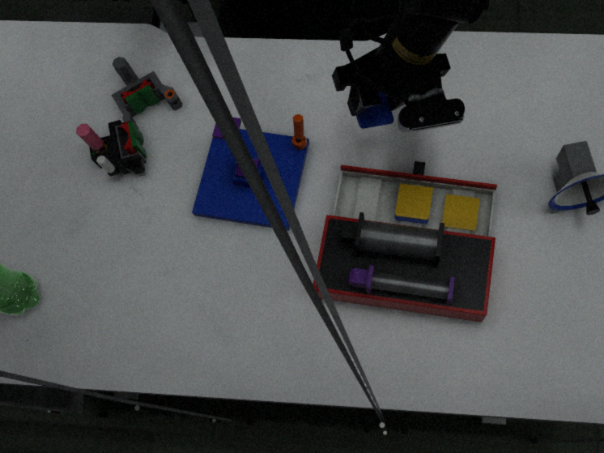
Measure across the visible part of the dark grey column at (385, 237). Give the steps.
Physical size ≈ 13.5 cm
Opposite edges: (339, 232), (442, 245)
Apparent size = √((442 − 339)² + (245 − 232)²) = 104 px
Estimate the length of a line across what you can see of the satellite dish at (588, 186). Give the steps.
Physical size ≈ 7.6 cm
Opposite edges: (555, 209), (594, 165)
Apparent size = √((594 − 555)² + (209 − 165)²) = 59 px
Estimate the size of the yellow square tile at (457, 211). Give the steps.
Physical size ≈ 4.8 cm
Opposite edges: (443, 210), (477, 214)
Apparent size = √((477 − 443)² + (214 − 210)²) = 34 px
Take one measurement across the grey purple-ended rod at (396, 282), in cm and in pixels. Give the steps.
Physical size ≈ 13.6 cm
Opposite edges: (348, 276), (453, 291)
Apparent size = √((453 − 348)² + (291 − 276)²) = 106 px
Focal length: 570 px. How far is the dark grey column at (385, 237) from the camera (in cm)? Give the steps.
Depth = focal length × physical size / apparent size = 570 × 13.5 / 104 = 74.0 cm
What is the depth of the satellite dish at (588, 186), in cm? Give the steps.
Depth = focal length × physical size / apparent size = 570 × 7.6 / 59 = 73.4 cm
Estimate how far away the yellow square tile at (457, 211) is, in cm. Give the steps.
Depth = focal length × physical size / apparent size = 570 × 4.8 / 34 = 80.5 cm
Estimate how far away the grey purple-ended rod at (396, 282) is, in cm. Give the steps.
Depth = focal length × physical size / apparent size = 570 × 13.6 / 106 = 73.1 cm
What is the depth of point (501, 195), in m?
0.826
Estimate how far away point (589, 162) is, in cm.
76.0
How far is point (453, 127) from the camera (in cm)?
85.7
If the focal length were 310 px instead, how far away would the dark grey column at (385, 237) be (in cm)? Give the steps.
Depth = focal length × physical size / apparent size = 310 × 13.5 / 104 = 40.2 cm
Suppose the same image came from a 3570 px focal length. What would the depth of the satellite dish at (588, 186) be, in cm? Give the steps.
Depth = focal length × physical size / apparent size = 3570 × 7.6 / 59 = 459.9 cm
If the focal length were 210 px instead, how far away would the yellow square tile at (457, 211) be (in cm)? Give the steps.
Depth = focal length × physical size / apparent size = 210 × 4.8 / 34 = 29.6 cm
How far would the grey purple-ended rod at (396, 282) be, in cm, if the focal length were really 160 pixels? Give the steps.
Depth = focal length × physical size / apparent size = 160 × 13.6 / 106 = 20.5 cm
